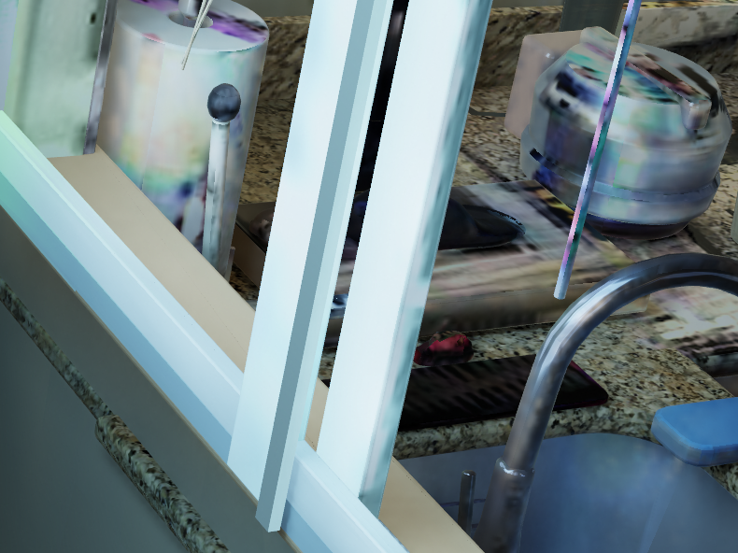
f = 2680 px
Input: What's the camera's distance to the blue rounded block at (724,433)? Measure in m.
Output: 2.57 metres.
Input: What's the range from the camera to the sink faucet at (503,486)? Measure in m.
Output: 2.05 metres.
Input: The point at (236,77) to the sink faucet at (503,486), how far? Measure in m.
Output: 0.59 metres.
